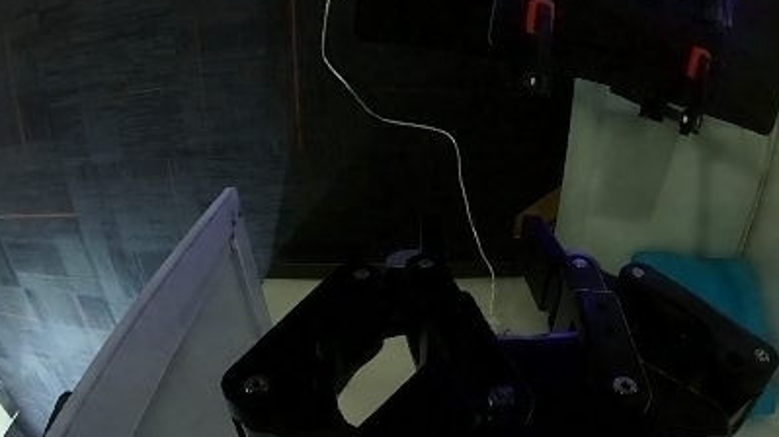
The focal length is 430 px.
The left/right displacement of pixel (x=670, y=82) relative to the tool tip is 28.5 centimetres right.
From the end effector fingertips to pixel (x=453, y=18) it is 32.3 centimetres.
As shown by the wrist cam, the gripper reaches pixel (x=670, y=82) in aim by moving up.
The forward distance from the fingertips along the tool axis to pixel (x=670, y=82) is 30.0 centimetres.
